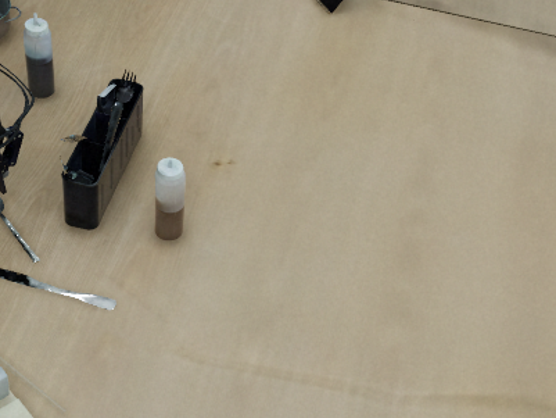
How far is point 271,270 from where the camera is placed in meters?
1.730

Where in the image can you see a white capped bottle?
[165,209]

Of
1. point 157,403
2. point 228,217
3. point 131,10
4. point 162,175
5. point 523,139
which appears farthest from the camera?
point 131,10

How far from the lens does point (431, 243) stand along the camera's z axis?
1.800m

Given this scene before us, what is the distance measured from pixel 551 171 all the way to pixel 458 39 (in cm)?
40.1

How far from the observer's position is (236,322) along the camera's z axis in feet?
5.420

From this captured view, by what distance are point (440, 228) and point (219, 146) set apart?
426 mm

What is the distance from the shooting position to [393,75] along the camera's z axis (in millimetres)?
2096

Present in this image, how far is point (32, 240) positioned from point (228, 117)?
1.471 feet

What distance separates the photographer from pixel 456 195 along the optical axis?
1884mm

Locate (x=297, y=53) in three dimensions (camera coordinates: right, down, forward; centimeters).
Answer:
(3.9, -31.3, 211.7)

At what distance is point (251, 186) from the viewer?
185.5cm

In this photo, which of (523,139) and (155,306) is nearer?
(155,306)

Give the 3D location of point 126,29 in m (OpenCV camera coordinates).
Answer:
(-0.302, -0.358, 2.118)

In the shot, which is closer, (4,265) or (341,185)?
(4,265)

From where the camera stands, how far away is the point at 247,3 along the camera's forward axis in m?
2.214

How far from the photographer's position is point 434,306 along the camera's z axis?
1707mm

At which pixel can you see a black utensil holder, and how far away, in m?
(94, 207), 1.716 m

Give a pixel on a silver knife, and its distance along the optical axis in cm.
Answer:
(86, 296), 165.8 cm

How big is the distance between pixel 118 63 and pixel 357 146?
0.494 meters
